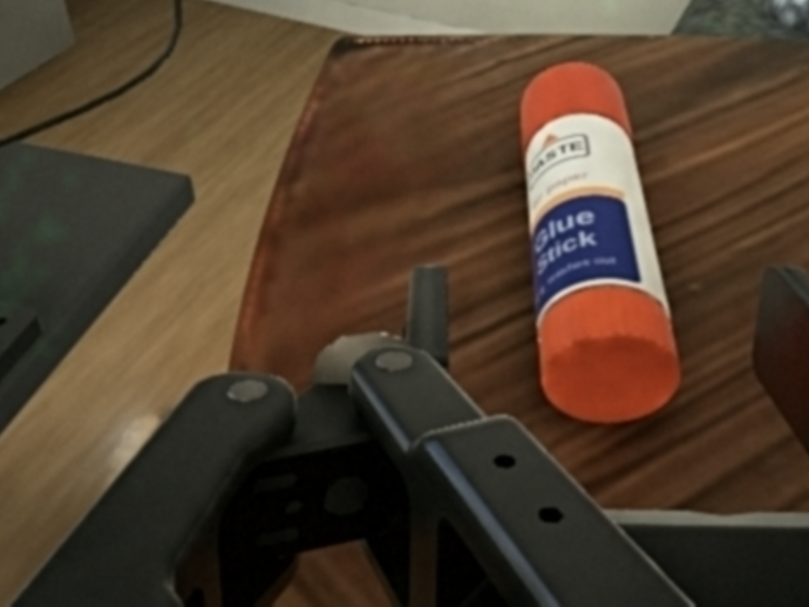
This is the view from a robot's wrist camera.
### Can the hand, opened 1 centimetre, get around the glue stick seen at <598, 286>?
no

